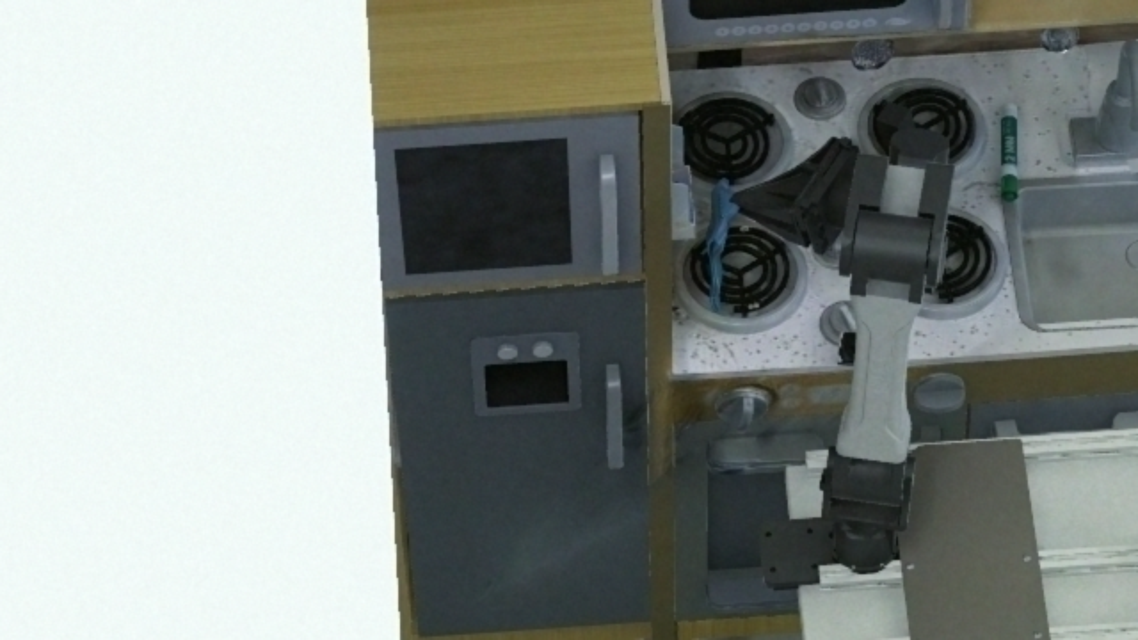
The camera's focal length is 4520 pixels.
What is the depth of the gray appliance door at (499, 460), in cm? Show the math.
Physical span ≈ 25.2 cm
Opposite edges: (402, 467), (647, 451)
Apparent span = √((647 − 402)² + (467 − 451)²) = 246 px
Distance from the camera = focal length × physical span / apparent span = 4520 × 25.2 / 246 = 463.0 cm
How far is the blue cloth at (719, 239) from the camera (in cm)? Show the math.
Physical span ≈ 12.8 cm
Opposite edges: (711, 308), (727, 181)
Apparent span = √((727 − 711)² + (308 − 181)²) = 128 px
Distance from the camera = focal length × physical span / apparent span = 4520 × 12.8 / 128 = 452.0 cm
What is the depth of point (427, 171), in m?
4.227
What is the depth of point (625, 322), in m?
4.459
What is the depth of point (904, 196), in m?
4.157
